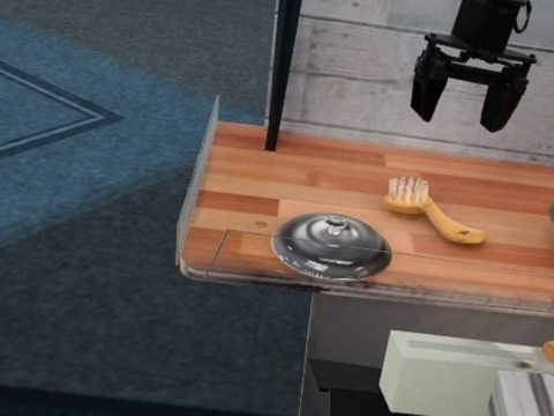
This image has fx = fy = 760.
Operator: Please report the distance between the lens and the yellow brush seen at 409,201.
Robot: 61.7 cm
Operator: Please report the distance between the lens and the point at 421,94.
Robot: 60.2 cm
Operator: Please report the distance between the lens and the point at 504,322.
Robot: 54.8 cm
Operator: Please report the distance between the lens and the point at 506,411.
Robot: 37.3 cm
Operator: Please report the distance between the lens and the point at 307,392.
Robot: 58.8 cm
Operator: Please report the distance between the lens and the point at 518,342.
Robot: 55.6 cm
